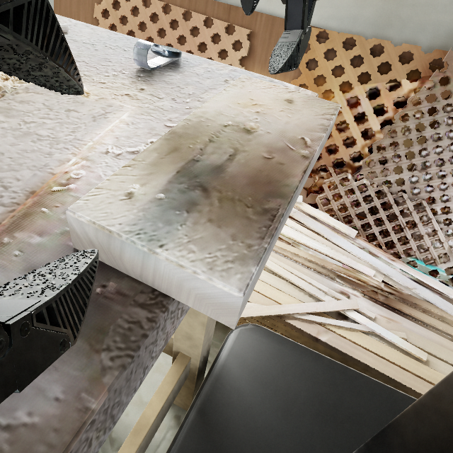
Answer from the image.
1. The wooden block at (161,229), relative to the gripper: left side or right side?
Right
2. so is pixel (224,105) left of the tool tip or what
No
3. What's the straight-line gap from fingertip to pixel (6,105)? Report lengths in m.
0.240 meters
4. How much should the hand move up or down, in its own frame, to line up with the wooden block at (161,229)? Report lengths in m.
0.033 meters down
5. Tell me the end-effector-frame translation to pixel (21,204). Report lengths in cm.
8.1 centimeters left; 2.3 centimeters down; 5.1 centimeters forward
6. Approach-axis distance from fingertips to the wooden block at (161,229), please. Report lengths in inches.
0.5 inches
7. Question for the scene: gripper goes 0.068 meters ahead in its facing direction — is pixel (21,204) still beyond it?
No
